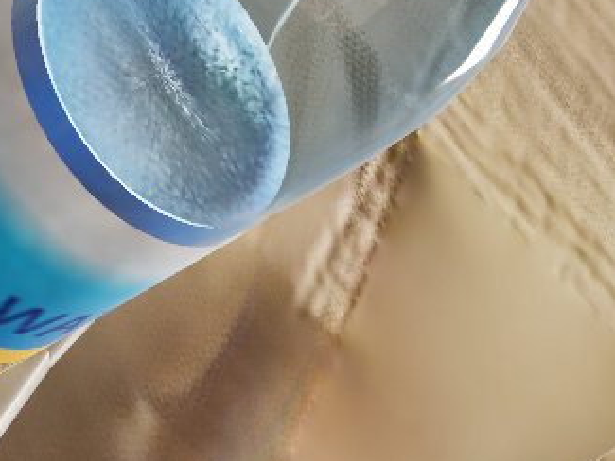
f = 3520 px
(1) how far away is pixel (564,118) from the camera in this shot
Roughly is fine.
Solution: 106 cm
(2) how far away is pixel (428,210) from the camera in this shot
Roughly is fine.
Solution: 99 cm
(3) how far away is pixel (14,197) from the camera in this shot
Roughly is fine.
Solution: 61 cm
